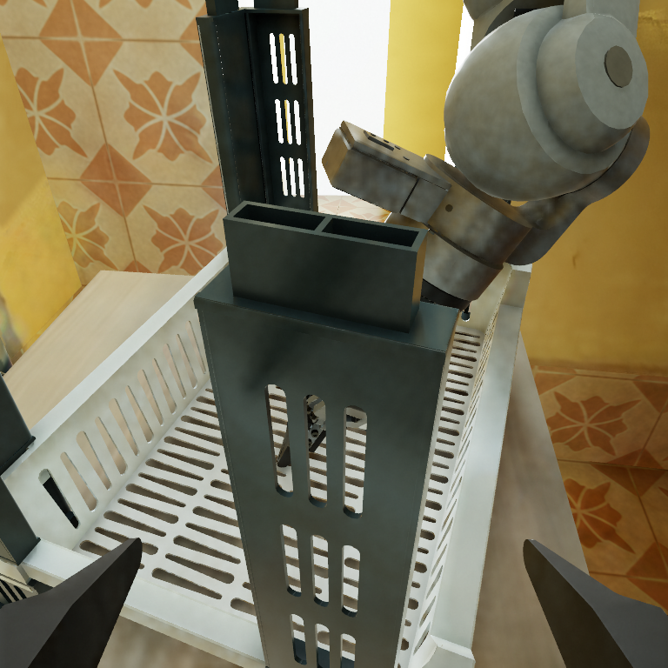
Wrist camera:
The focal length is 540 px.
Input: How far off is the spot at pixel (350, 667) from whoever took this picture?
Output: 233 mm
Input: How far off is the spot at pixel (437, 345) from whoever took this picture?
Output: 102 mm
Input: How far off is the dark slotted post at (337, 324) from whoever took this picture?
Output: 107 mm
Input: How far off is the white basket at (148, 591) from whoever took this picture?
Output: 263 mm
